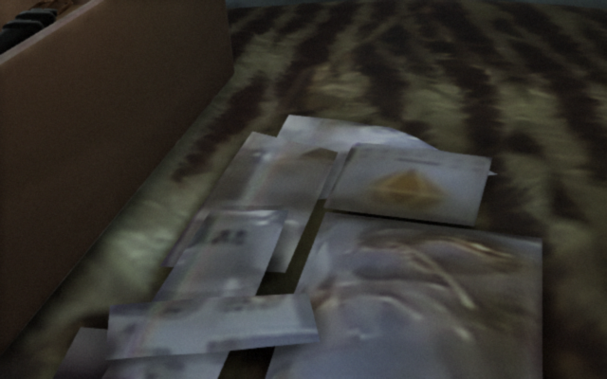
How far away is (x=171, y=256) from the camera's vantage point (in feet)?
0.505

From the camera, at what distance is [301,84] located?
0.242 metres

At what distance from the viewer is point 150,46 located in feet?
0.585

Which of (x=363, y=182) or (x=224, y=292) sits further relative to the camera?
(x=363, y=182)

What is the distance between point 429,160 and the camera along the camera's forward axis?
0.177 meters

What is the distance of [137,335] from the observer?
0.123m

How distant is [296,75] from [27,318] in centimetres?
14.7

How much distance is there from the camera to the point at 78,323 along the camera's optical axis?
140mm

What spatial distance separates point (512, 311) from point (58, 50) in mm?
114

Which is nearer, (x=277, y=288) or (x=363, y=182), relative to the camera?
(x=277, y=288)

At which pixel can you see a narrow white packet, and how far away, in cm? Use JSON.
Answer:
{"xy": [218, 327], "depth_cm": 12.2}

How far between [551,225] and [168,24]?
0.409ft

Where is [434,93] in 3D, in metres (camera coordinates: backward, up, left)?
(-0.230, 0.036, -0.049)

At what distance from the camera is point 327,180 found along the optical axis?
177 millimetres

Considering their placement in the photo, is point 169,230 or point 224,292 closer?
point 224,292

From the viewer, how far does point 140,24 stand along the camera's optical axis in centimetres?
17.2

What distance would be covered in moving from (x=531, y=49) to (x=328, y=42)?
87 mm

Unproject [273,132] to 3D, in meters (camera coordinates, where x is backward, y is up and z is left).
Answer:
(-0.209, 0.020, 0.010)
